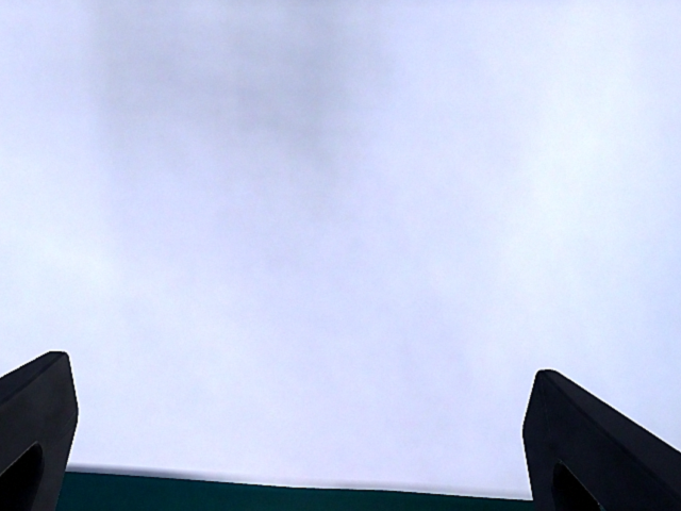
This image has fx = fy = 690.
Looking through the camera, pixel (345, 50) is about 9.2 in away.
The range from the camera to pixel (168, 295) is 11.3 in.
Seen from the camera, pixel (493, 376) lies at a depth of 12.3 in.
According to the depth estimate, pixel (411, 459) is 13.3 in from the camera.
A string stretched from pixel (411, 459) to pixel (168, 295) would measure 5.7 in.
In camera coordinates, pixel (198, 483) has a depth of 13.8 in.
